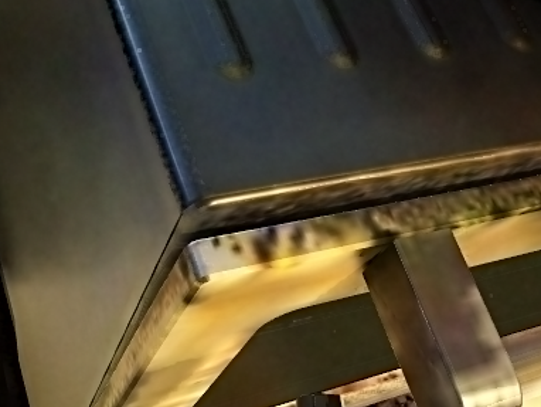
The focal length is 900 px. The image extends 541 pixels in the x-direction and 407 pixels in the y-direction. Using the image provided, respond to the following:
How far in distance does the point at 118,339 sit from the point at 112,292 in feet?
0.041

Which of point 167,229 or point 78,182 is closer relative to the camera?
point 167,229

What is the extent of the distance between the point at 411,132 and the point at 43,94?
0.122m

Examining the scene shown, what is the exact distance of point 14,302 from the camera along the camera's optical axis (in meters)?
0.370

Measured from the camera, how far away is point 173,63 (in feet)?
0.643

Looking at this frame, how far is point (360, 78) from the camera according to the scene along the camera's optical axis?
0.212 meters

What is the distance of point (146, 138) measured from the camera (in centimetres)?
19.5

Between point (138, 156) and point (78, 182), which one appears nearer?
point (138, 156)

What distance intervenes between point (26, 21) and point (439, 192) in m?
0.142

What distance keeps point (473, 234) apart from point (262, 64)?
6.5 centimetres

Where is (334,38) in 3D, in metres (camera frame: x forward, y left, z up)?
(0.214, -0.015, 0.039)

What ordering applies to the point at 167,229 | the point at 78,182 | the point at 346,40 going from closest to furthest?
1. the point at 167,229
2. the point at 346,40
3. the point at 78,182

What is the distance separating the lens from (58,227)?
0.283 m

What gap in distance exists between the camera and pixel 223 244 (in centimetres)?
18.2

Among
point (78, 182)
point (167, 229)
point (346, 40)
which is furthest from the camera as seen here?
point (78, 182)

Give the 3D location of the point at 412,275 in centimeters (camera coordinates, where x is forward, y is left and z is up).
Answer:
(19.5, -3.1, -1.6)

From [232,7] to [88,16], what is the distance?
3.7 centimetres

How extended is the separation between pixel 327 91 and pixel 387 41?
0.086 feet

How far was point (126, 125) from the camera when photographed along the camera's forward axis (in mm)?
206

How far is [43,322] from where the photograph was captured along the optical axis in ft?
1.070

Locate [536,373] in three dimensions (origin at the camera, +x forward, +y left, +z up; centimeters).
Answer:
(19.9, -5.9, -3.7)

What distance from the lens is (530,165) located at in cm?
22.7
